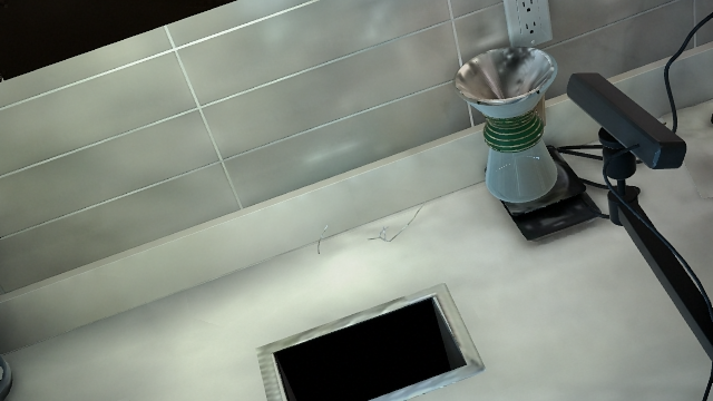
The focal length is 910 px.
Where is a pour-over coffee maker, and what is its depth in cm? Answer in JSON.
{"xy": [519, 156], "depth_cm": 140.8}
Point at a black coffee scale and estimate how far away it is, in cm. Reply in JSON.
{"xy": [563, 206], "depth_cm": 144.5}
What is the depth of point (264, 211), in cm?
148.8
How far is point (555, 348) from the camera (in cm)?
125.8
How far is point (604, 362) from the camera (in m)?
1.22
